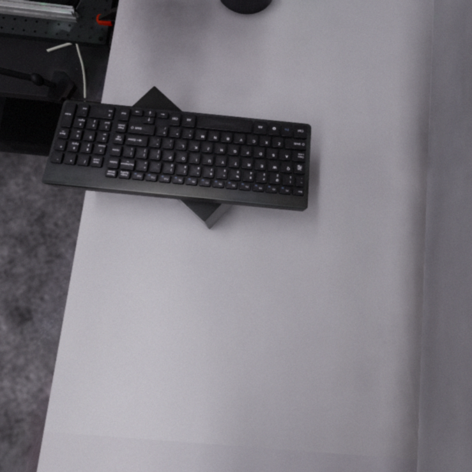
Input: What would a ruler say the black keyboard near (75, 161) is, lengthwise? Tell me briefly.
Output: It's 362 millimetres long.
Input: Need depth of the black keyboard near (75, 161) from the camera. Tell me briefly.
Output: About 335 millimetres from the camera.
